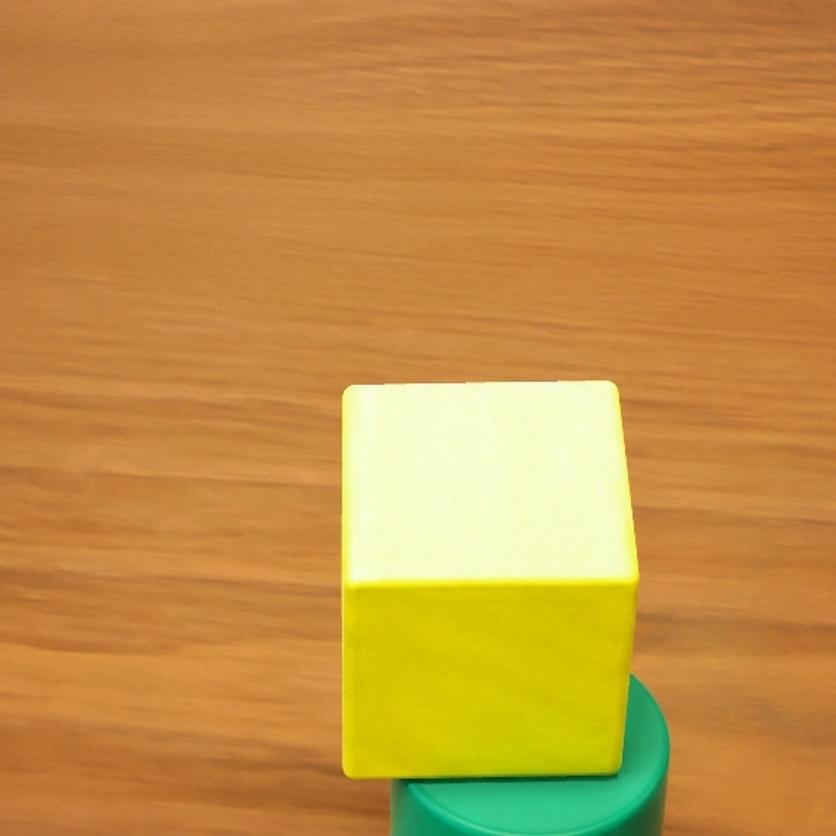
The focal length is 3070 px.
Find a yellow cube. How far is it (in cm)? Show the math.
Pixel: (450, 649)
Opposite edges: (490, 383), (490, 776)
Span in the image = 776 - 383 = 393 px
Real span ≈ 4.0 cm
Distance from the camera = focal length · real span / span in the image = 3070 · 4.0 / 393 = 31.2 cm
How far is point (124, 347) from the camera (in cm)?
46.4
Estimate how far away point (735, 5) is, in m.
0.537
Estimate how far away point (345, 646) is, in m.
0.303
